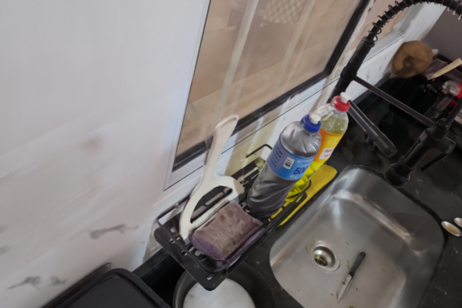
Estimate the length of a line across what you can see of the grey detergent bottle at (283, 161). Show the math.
Real span ~ 6.4 cm
Endpoints: (269, 153), (304, 173)
Apparent span = sqrt((304 - 269)**2 + (173 - 153)**2) = 40 px
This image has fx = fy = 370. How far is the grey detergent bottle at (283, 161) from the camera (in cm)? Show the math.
Depth = focal length * real span / apparent span = 370 * 6.4 / 40 = 59.2 cm
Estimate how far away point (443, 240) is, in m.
1.09
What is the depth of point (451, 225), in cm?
109.6
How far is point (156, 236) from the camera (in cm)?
60.5
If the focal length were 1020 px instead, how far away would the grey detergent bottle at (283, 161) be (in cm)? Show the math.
Depth = focal length * real span / apparent span = 1020 * 6.4 / 40 = 163.2 cm
